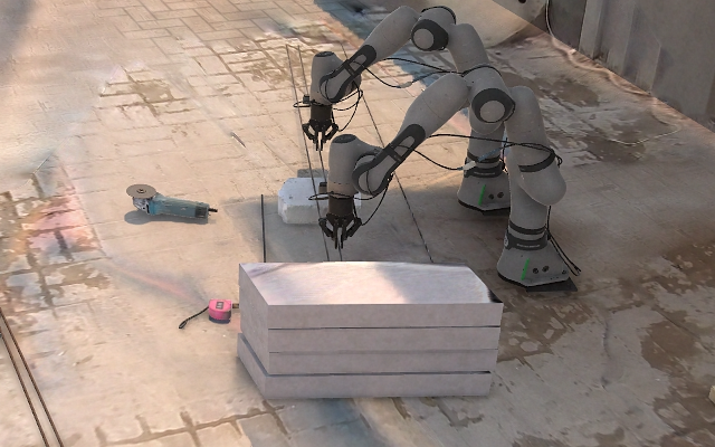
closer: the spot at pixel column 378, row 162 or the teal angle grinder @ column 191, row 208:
spot at pixel column 378, row 162
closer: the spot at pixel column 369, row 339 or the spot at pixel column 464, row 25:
spot at pixel column 369, row 339
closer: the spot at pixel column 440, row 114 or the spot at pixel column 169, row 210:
spot at pixel column 440, row 114
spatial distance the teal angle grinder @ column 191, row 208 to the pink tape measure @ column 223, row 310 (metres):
0.6
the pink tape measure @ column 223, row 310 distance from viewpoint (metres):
3.2
